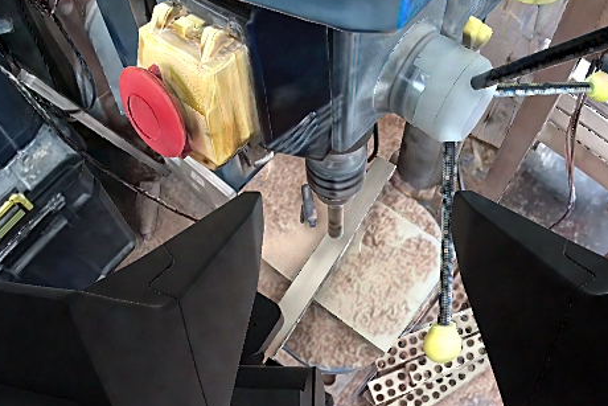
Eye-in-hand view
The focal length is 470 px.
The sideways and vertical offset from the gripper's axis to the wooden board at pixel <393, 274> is 6 centimeters to the right and 27 centimeters down.
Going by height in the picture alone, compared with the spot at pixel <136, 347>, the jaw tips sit higher.
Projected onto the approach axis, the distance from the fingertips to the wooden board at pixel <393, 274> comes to 32 centimeters.
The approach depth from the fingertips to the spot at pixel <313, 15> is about 4 centimeters.
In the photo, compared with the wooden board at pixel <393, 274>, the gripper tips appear higher.
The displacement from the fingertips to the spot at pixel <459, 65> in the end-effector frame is 7 centimeters to the right, 0 centimeters up and 16 centimeters forward.
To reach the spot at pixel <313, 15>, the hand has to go left.
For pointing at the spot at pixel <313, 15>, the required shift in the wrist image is up.
